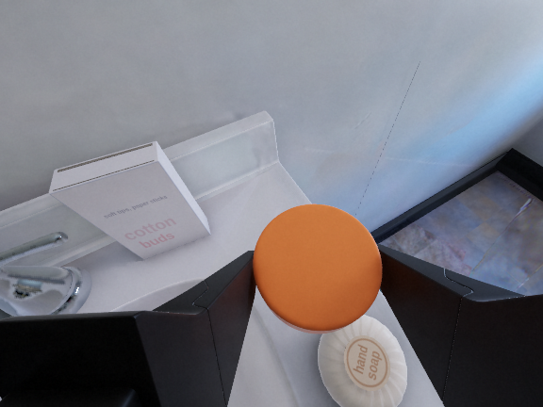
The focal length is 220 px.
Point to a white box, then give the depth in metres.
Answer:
(118,182), 0.164 metres

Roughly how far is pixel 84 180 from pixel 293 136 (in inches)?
9.16

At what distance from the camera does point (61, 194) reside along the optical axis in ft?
0.52

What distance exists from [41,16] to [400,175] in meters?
0.71

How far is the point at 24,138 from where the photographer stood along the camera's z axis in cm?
18.3

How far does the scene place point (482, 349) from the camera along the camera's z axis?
48mm

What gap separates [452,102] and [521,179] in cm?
124.4

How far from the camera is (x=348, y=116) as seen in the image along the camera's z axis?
0.33 metres

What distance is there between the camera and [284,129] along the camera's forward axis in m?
0.29

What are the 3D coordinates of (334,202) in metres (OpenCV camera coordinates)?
(0.165, -0.004, 0.541)

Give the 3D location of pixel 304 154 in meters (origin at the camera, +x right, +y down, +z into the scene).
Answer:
(0.059, -0.079, 0.352)

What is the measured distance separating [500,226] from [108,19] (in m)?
1.58

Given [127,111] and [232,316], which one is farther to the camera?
[127,111]

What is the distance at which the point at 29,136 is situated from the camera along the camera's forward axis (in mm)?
183

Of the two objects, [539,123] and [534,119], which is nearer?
[534,119]

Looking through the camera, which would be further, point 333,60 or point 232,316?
point 333,60

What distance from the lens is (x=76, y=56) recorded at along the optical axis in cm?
16.1

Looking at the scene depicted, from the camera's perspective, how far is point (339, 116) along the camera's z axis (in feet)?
1.05
